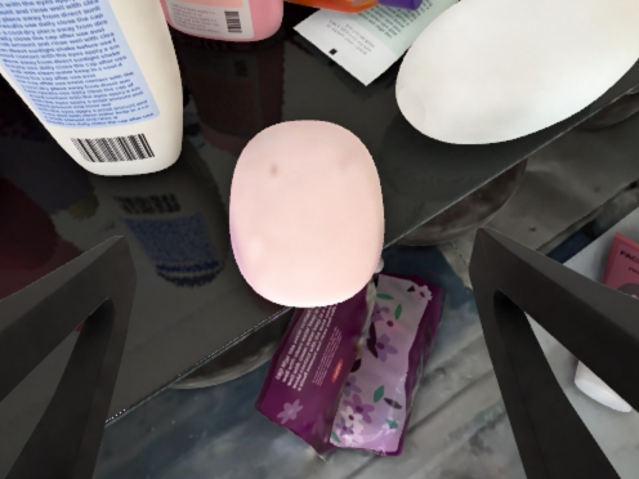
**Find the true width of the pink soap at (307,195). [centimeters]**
6.2 centimeters.

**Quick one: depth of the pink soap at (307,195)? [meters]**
0.194 meters.

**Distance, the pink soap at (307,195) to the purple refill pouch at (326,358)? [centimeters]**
25.8 centimeters.

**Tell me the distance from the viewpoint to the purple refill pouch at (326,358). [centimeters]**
40.7 centimeters.

